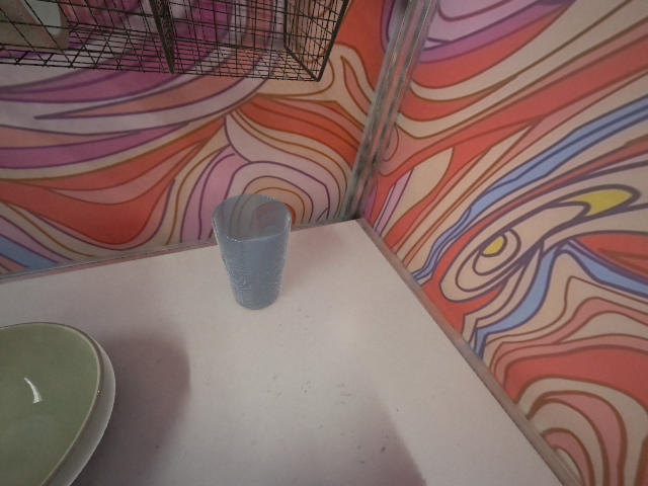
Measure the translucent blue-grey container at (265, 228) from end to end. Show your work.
Actual size ≈ 15.2 cm
Endpoints: (251, 193), (251, 309)
Size in the image = 309 - 193 = 116 px
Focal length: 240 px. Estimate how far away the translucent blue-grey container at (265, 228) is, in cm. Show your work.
Distance = focal length * actual size / size in the image = 240 * 15.2 / 116 = 31.4 cm
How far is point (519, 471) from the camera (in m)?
0.249
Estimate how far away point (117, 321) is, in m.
0.287
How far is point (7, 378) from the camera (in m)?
0.217
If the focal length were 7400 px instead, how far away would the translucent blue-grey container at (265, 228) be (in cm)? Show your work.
Distance = focal length * actual size / size in the image = 7400 * 15.2 / 116 = 969.7 cm
